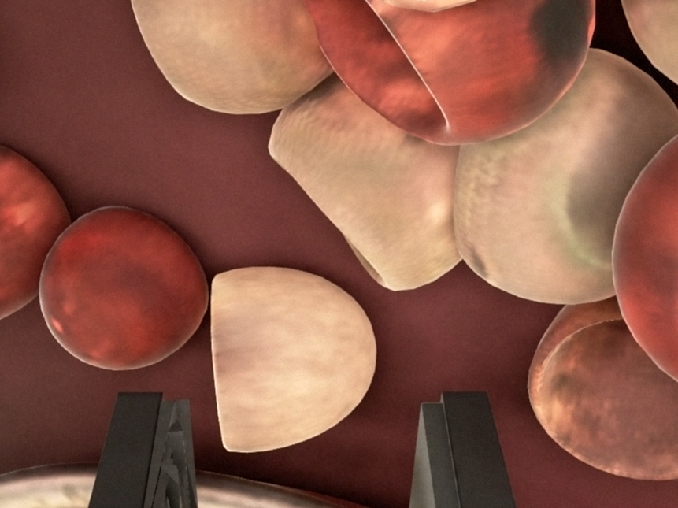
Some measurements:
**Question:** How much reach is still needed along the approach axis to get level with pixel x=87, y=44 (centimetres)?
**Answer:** 5.2 centimeters

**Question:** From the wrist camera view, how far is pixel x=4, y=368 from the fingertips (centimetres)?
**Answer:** 10.3 centimeters

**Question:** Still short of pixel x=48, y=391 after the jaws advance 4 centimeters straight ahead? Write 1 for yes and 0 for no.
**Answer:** 1

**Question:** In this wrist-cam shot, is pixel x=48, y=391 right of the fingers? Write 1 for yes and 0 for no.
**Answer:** 0

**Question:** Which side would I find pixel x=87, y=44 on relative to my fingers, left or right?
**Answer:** left

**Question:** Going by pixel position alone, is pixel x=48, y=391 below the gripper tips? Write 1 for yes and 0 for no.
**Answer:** 0

